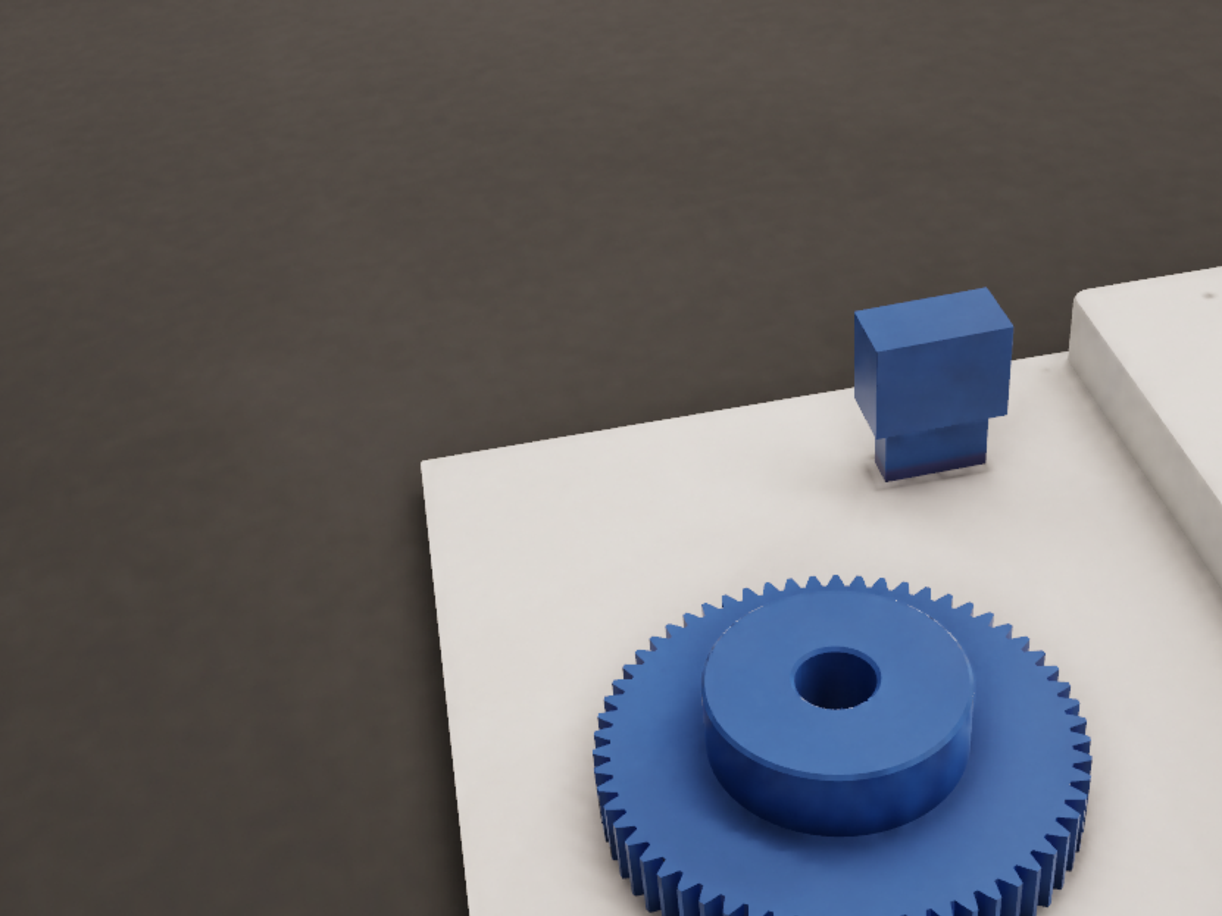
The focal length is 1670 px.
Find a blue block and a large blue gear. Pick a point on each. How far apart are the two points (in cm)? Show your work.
Blue block: at (912, 359), depth ≈ 25.0 cm
Large blue gear: at (844, 705), depth ≈ 21.7 cm
Difference across the image ≈ 5.1 cm
Depth difference = 25.0 − 21.7 = 3.3 cm
Distance = √(difference across the image² + depth difference²) = √(5.1² + 3.3²) = 6.1 cm
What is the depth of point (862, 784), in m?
0.195
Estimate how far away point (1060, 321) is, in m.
0.307
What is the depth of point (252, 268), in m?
0.358
